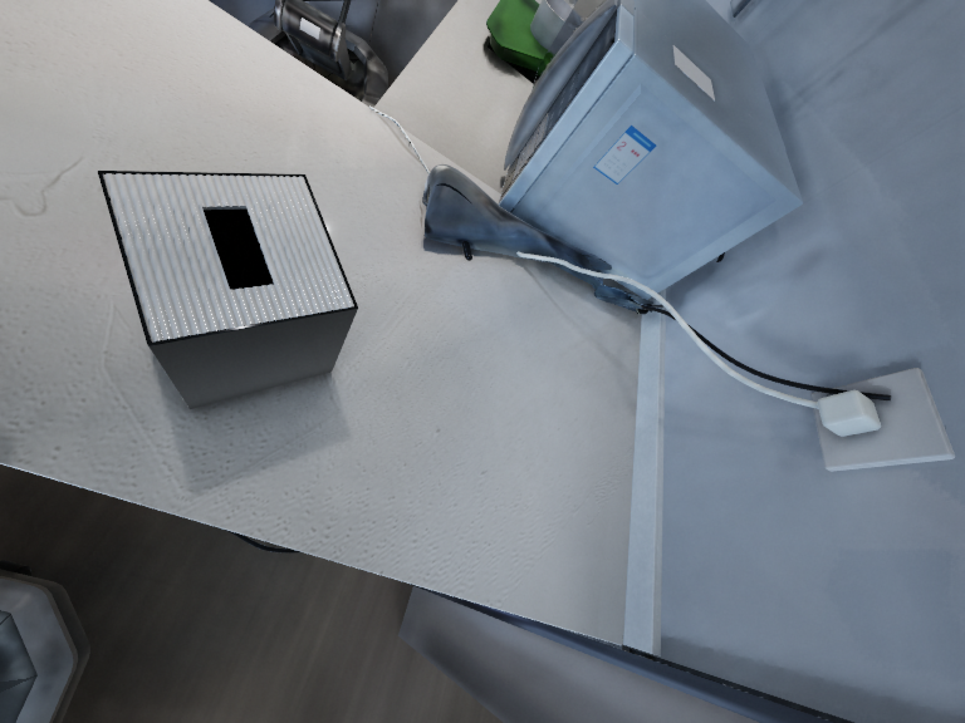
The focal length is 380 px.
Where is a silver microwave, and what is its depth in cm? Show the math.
Position in the image: (599, 170)
Edge pixels: (540, 63), (781, 218)
Size in pixels = sqrt((781 - 540)^2 + (218 - 63)^2) = 287 px
Actual size: about 39.6 cm
Depth = focal length * actual size / size in pixels = 380 * 39.6 / 287 = 52.4 cm
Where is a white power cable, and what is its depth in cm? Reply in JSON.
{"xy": [857, 417], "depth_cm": 34.5}
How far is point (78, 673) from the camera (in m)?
0.686
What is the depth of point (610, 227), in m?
0.599
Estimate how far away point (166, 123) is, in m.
0.442
